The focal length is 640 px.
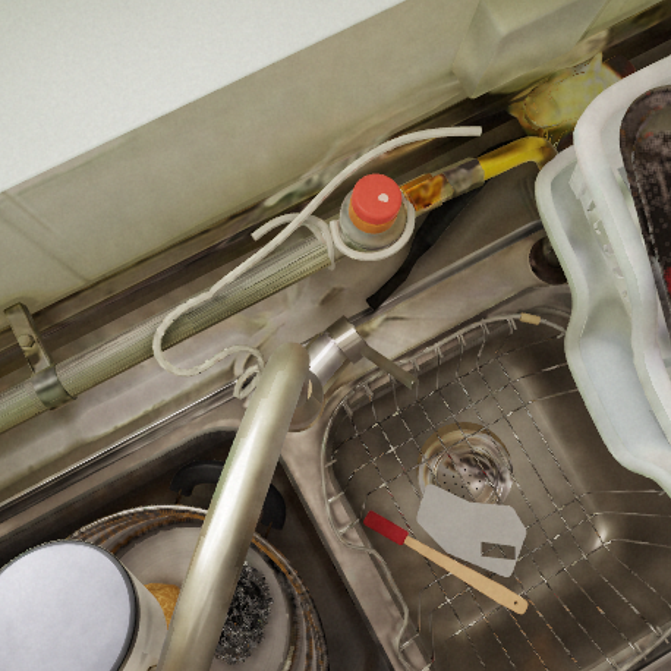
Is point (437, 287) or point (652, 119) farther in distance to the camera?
point (437, 287)

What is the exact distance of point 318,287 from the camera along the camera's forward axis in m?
0.569

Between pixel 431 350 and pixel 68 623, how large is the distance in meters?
0.382

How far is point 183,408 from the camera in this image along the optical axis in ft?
1.784

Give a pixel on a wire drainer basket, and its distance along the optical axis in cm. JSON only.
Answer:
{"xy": [531, 318], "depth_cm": 56.9}

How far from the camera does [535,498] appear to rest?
2.378 ft

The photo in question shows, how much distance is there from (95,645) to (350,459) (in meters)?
0.487

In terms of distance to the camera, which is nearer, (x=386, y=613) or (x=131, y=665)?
(x=131, y=665)

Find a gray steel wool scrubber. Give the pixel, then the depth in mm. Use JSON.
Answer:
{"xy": [249, 591], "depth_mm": 679}

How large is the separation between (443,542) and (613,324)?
0.271 metres

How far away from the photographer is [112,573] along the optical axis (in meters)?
0.255

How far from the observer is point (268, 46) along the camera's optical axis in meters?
0.354

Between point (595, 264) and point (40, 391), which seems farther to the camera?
point (595, 264)

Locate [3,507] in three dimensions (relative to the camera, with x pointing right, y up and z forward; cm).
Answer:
(-27.2, -14.1, 52.3)

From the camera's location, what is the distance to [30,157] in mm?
337

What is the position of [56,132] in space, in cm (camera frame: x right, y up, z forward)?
(-14.7, 10.7, 34.0)

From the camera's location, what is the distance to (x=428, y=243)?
57.0 centimetres

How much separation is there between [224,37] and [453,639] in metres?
0.618

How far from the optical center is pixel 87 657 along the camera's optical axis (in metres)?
0.241
